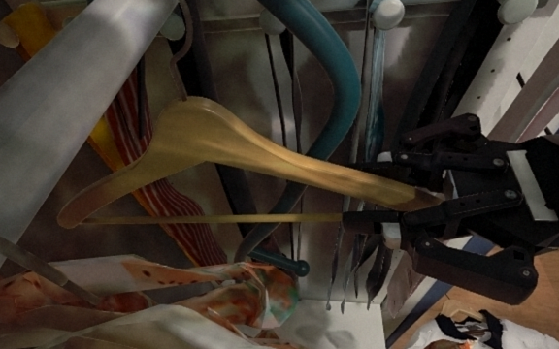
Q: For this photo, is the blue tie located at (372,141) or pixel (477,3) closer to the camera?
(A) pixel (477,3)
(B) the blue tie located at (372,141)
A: (A) pixel (477,3)
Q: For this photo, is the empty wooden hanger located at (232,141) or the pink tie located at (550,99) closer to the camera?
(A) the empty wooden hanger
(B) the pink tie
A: (A) the empty wooden hanger
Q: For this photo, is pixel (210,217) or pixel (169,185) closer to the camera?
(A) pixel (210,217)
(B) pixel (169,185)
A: (A) pixel (210,217)
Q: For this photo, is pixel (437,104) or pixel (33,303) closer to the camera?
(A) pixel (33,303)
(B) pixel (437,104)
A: (A) pixel (33,303)
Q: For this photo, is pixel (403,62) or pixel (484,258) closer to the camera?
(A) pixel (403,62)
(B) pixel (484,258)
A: (B) pixel (484,258)
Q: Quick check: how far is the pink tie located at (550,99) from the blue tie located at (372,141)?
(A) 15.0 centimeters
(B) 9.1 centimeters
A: (A) 15.0 centimeters
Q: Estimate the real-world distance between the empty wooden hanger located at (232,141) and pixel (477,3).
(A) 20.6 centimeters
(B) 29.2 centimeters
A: (A) 20.6 centimeters
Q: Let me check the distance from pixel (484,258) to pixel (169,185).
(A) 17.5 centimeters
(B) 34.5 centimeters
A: (B) 34.5 centimeters
